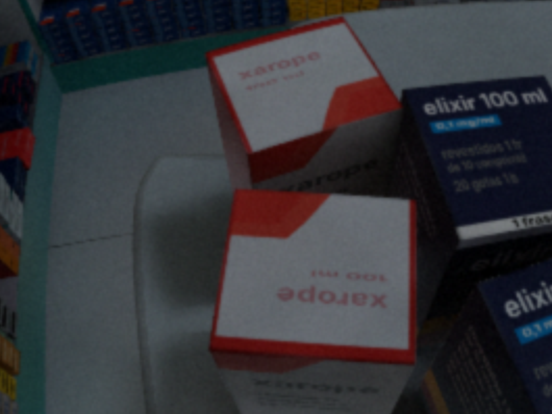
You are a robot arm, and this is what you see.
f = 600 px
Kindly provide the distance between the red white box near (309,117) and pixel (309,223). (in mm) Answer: That's roughly 45mm.
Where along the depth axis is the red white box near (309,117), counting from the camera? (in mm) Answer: It's 217mm away.
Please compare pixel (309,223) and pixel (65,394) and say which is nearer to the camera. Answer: Pixel (309,223) is nearer the lens.
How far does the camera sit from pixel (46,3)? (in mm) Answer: I'd say 1315mm.
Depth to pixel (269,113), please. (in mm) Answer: Pixel (269,113) sits about 219mm away.
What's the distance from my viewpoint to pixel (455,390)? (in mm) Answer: 220mm.
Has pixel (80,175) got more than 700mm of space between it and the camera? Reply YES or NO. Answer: YES
